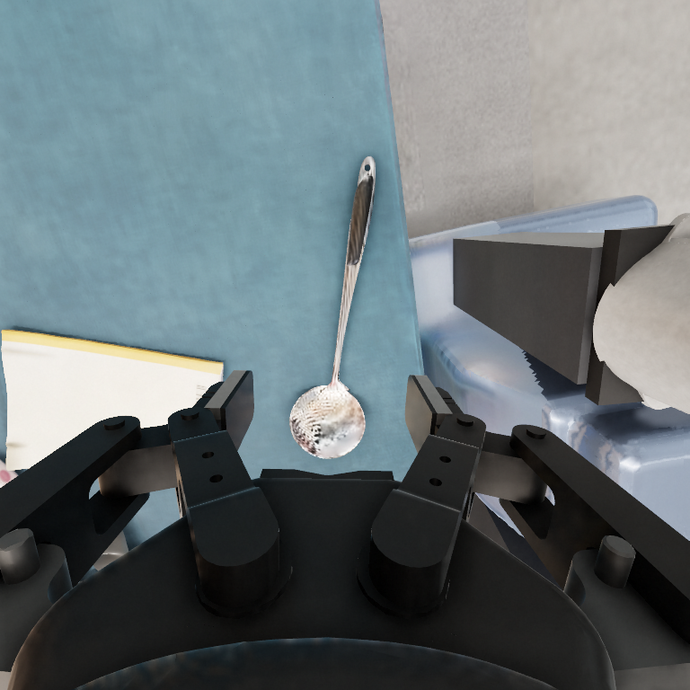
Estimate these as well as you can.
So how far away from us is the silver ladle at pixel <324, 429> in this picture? approx. 14.6 in
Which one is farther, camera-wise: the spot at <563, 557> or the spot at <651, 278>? the spot at <651, 278>
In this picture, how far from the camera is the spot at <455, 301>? approx. 30.5 in
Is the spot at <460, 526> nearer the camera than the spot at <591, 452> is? yep
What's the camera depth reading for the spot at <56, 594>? approx. 2.5 in
